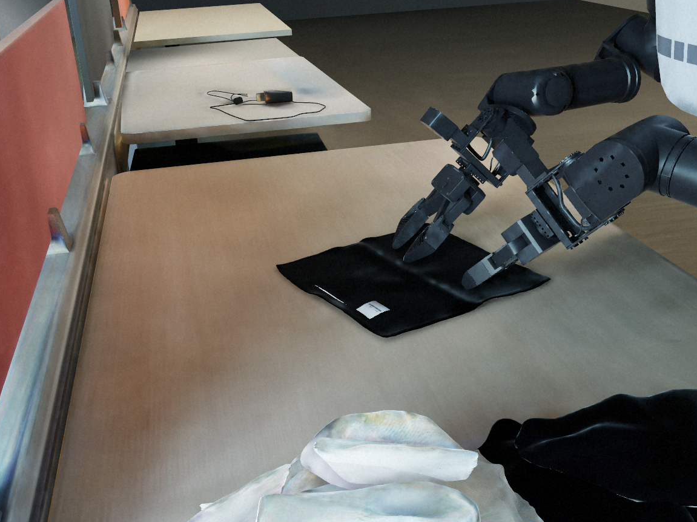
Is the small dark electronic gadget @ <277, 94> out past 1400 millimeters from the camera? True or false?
true
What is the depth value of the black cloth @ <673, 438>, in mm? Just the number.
685
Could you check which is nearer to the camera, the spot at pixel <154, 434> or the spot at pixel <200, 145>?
spot at pixel <154, 434>
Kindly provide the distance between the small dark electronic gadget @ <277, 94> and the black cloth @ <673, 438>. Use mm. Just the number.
1897
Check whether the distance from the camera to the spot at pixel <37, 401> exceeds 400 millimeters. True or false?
true
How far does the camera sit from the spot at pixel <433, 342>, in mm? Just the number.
1067
